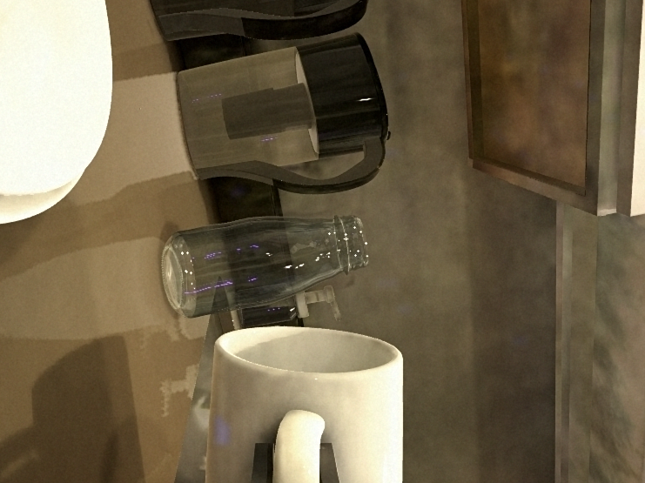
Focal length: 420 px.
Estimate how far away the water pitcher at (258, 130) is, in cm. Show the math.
Physical size ≈ 24.5 cm
Edges: (186, 146), (379, 105)
Apparent size = √((379 − 186)² + (146 − 105)²) = 197 px
Depth = focal length × physical size / apparent size = 420 × 24.5 / 197 = 52.2 cm
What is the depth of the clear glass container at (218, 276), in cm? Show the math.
Physical size ≈ 16.4 cm
Edges: (162, 279), (366, 238)
Apparent size = √((366 − 162)² + (279 − 238)²) = 208 px
Depth = focal length × physical size / apparent size = 420 × 16.4 / 208 = 33.1 cm
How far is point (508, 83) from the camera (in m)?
0.593
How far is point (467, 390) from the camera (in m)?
0.865
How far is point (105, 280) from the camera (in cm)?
23.3
